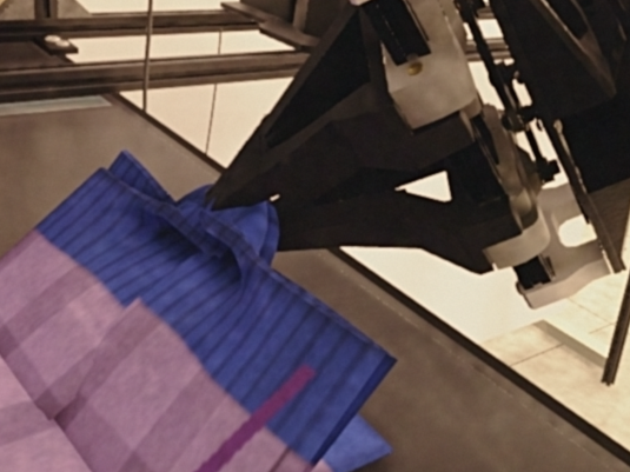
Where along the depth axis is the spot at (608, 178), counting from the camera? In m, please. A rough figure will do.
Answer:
0.23 metres
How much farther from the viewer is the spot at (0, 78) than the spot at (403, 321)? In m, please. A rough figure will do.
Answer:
0.21 metres
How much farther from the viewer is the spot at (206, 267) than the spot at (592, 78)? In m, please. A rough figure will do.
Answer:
0.06 metres
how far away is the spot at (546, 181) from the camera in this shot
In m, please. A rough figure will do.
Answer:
0.27 metres
